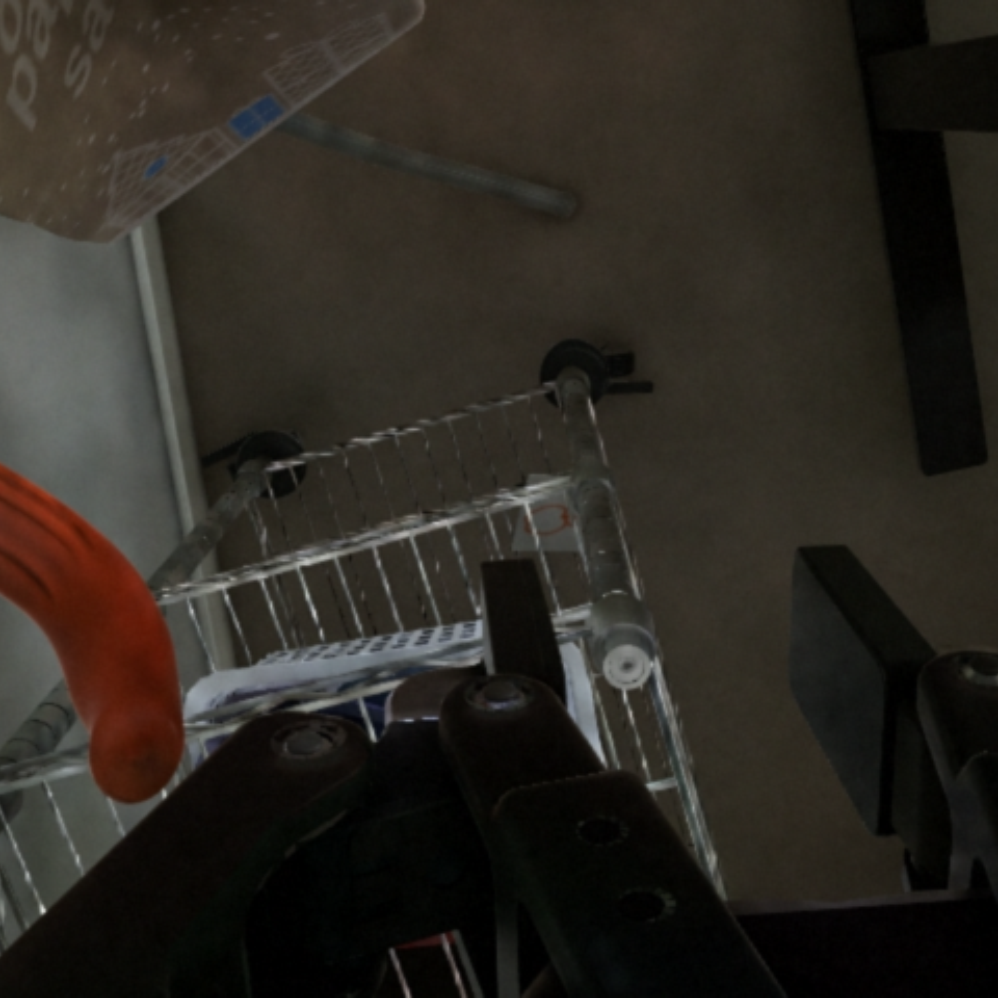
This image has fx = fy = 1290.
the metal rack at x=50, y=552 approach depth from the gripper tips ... 3.5 cm.
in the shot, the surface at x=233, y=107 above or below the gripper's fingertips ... Above.
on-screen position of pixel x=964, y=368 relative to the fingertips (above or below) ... Above.
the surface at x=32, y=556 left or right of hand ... Left.
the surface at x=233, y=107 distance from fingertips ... 41.4 cm.
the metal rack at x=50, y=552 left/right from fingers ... 9.0 cm left.
